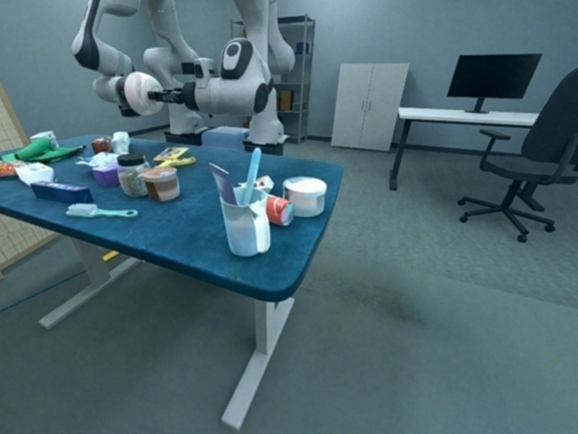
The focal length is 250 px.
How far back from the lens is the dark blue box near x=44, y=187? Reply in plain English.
The dark blue box near x=44, y=187 has a depth from the camera of 583 mm.
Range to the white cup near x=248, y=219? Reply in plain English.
The distance between the lens and the white cup near x=248, y=219 is 398 mm.
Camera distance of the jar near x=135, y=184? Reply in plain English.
In camera coordinates, the jar near x=135, y=184 has a depth of 615 mm.
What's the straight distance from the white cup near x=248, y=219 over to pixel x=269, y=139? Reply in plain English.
Between the white cup near x=248, y=219 and pixel x=269, y=139, the distance is 823 mm.
